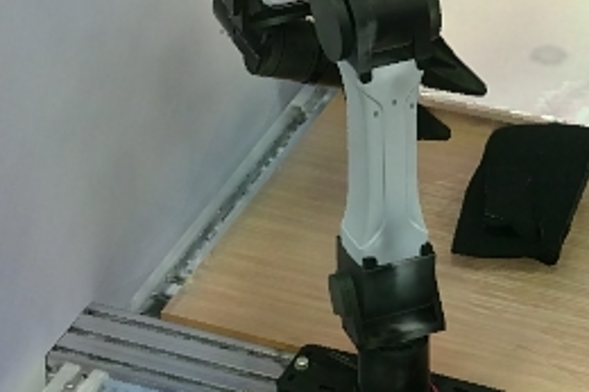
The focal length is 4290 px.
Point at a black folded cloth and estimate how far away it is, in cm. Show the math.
Position in the image: (504, 191)
Endpoints: (473, 174), (577, 208)
Apparent size = sqrt((577 - 473)^2 + (208 - 174)^2) = 109 px
Real size: about 10.6 cm
Distance = focal length * real size / apparent size = 4290 * 10.6 / 109 = 417.2 cm
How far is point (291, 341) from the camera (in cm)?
385.3
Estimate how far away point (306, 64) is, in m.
3.84
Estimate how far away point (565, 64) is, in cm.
424.5
